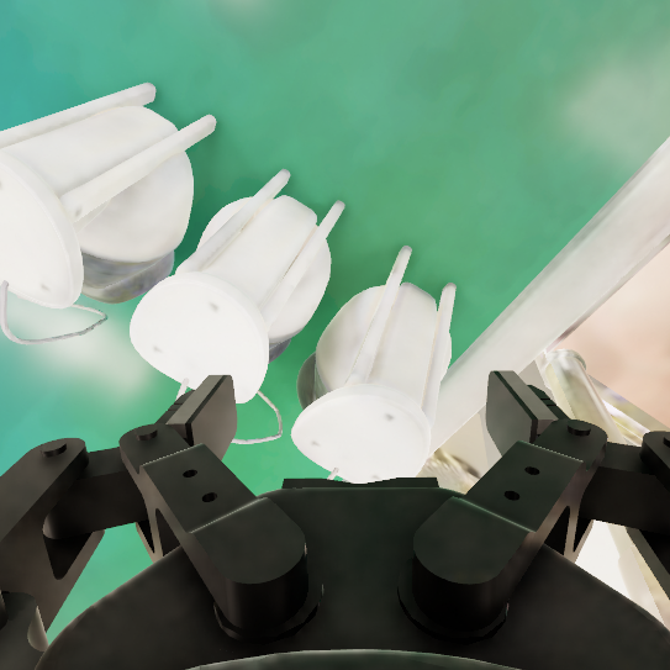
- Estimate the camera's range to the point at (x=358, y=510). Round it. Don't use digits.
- Three inches.
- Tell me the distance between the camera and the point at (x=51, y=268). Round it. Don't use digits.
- Eight inches.
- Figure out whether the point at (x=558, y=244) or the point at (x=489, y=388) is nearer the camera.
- The point at (x=489, y=388).
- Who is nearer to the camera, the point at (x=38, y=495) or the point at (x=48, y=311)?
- The point at (x=38, y=495).
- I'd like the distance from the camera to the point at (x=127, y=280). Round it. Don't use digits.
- Twelve inches.
